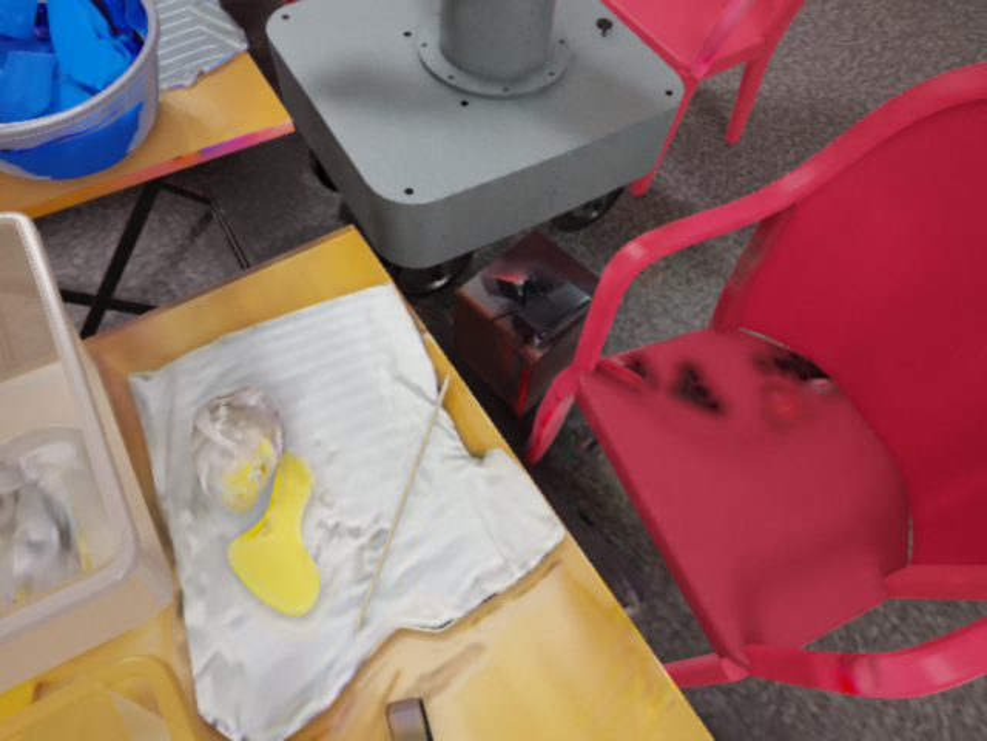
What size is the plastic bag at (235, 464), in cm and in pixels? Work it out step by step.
Real span ≈ 10.6 cm
Endpoints: (235, 389), (235, 512)
Apparent span = 512 - 389 = 123 px
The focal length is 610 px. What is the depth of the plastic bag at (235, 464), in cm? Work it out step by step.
Depth = focal length · real span / apparent span = 610 · 10.6 / 123 = 52.6 cm
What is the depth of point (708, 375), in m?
0.807
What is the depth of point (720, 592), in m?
0.677
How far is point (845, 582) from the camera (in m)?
0.693
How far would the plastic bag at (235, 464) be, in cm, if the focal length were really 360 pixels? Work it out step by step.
Depth = focal length · real span / apparent span = 360 · 10.6 / 123 = 31.0 cm
